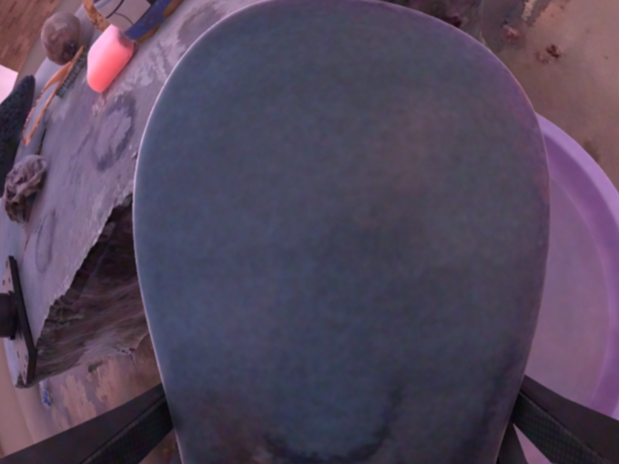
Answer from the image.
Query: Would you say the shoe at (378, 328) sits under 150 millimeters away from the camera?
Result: yes
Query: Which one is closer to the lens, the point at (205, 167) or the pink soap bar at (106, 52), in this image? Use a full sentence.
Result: The point at (205, 167) and the pink soap bar at (106, 52) differ in depth, and the closer of them is the point at (205, 167).
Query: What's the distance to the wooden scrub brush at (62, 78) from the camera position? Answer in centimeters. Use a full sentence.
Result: From where the picture was taken, the wooden scrub brush at (62, 78) is about 36.3 centimeters away.
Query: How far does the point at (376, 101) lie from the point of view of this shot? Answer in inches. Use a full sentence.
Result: The point at (376, 101) sits 2.5 inches from the camera.
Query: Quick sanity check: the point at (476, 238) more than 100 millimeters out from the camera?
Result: no
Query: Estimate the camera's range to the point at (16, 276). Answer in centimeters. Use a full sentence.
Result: The range from the camera to the point at (16, 276) is 35.6 centimeters.
